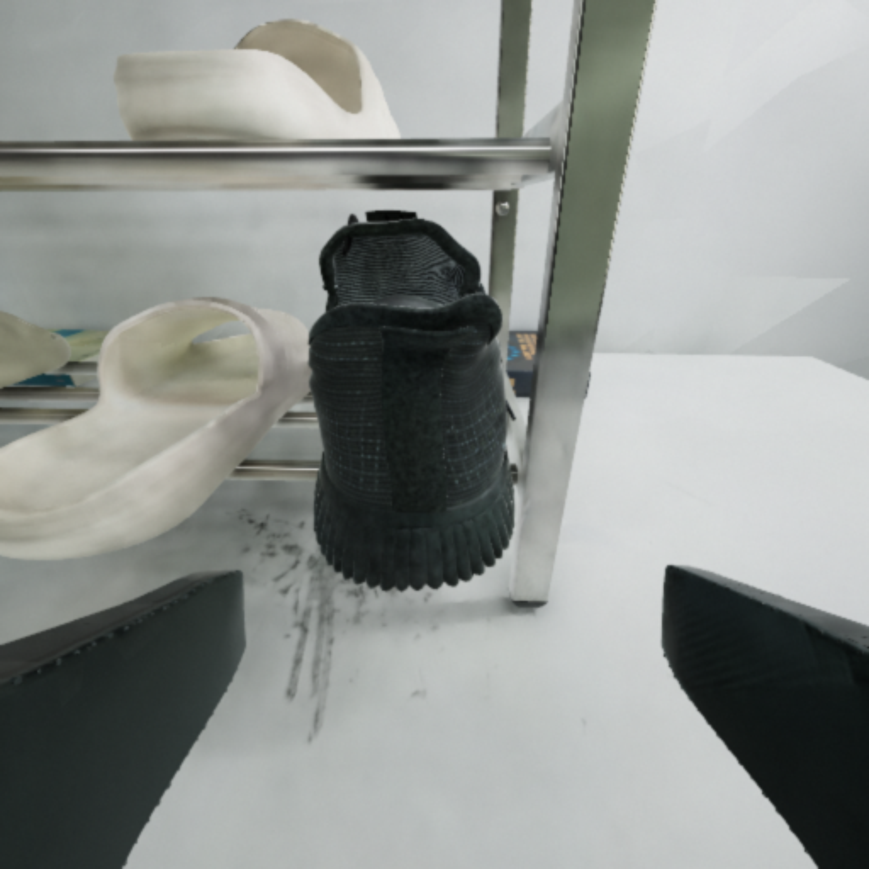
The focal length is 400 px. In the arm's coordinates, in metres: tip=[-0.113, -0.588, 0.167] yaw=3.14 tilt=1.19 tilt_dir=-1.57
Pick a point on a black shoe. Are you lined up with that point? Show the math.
Black shoe: pixel (430, 459)
Spot straight below the gripper: (447, 809)
Offset right in the image ~ -0.006 m
Offset up in the image ~ 0.048 m
Image right, in the arm's axes = (cos(yaw), sin(yaw)) = (cos(3.14), sin(3.14)) = (-1.000, 0.002)
Image up, in the arm's axes = (-sin(yaw), cos(yaw)) = (-0.002, -1.000)
Move = offset right * image right + offset up * image up = -0.006 * (-1.000, 0.002) + 0.048 * (-0.002, -1.000) = (0.006, -0.048) m
Target = tip + move = (-0.113, -0.588) + (0.006, -0.048) = (-0.107, -0.636) m
Distance to move = sqrt(0.006**2 + (-0.048)**2) = 0.048 m
Lined up (within 0.02 m)? 0.048 >= 0.02, so no
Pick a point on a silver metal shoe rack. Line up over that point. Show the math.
Silver metal shoe rack: pixel (579, 265)
Spot straight below the gripper: (447, 809)
Offset right in the image ~ 0.045 m
Offset up in the image ~ 0.084 m
Image right, in the arm's axes = (cos(yaw), sin(yaw)) = (cos(3.14), sin(3.14)) = (-1.000, 0.002)
Image up, in the arm's axes = (-sin(yaw), cos(yaw)) = (-0.002, -1.000)
Move = offset right * image right + offset up * image up = 0.045 * (-1.000, 0.002) + 0.084 * (-0.002, -1.000) = (-0.045, -0.084) m
Target = tip + move = (-0.113, -0.588) + (-0.045, -0.084) = (-0.158, -0.672) m
Distance to move = sqrt((-0.045)**2 + (-0.084)**2) = 0.095 m
Lined up before the move (within 0.02 m)? 0.095 >= 0.02, so no
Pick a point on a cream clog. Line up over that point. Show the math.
Cream clog: pixel (134, 477)
Spot straight below the gripper: (447, 809)
Offset right in the image ~ -0.123 m
Offset up in the image ~ 0.069 m
Image right, in the arm's axes = (cos(yaw), sin(yaw)) = (cos(3.14), sin(3.14)) = (-1.000, 0.002)
Image up, in the arm's axes = (-sin(yaw), cos(yaw)) = (-0.002, -1.000)
Move = offset right * image right + offset up * image up = -0.123 * (-1.000, 0.002) + 0.069 * (-0.002, -1.000) = (0.123, -0.069) m
Target = tip + move = (-0.113, -0.588) + (0.123, -0.069) = (0.010, -0.657) m
Distance to move = sqrt(0.123**2 + (-0.069)**2) = 0.141 m
Lined up before the move (within 0.02 m)? 0.141 >= 0.02, so no
